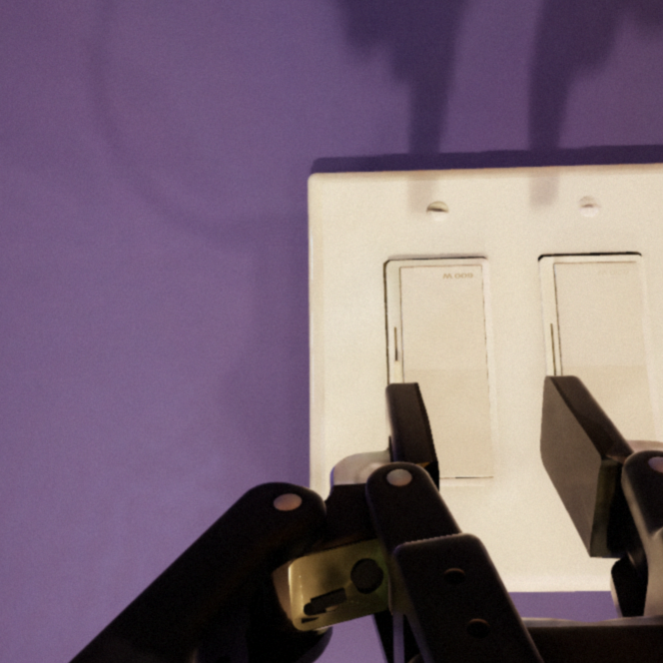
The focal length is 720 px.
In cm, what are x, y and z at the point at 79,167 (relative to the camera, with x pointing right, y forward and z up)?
(-8.1, 23.1, 5.3)

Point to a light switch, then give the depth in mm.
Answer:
[450,382], 208 mm

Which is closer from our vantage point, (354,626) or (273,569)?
(273,569)

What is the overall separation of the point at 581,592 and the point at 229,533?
138mm

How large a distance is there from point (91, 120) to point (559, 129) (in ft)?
0.50

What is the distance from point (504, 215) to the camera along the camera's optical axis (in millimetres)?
219

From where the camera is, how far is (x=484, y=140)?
230mm

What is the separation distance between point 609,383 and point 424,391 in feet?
0.17

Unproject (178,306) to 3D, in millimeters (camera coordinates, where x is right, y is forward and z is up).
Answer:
(-47, 222, 8)

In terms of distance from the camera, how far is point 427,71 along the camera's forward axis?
234 millimetres

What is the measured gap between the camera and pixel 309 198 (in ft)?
0.73

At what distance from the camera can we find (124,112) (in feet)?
0.77

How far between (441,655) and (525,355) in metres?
0.14

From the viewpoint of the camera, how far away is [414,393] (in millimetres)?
153

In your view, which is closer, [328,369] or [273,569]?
[273,569]

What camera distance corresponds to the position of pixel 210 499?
21.1cm

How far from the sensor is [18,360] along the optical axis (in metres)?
0.22

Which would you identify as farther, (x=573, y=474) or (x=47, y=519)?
(x=47, y=519)
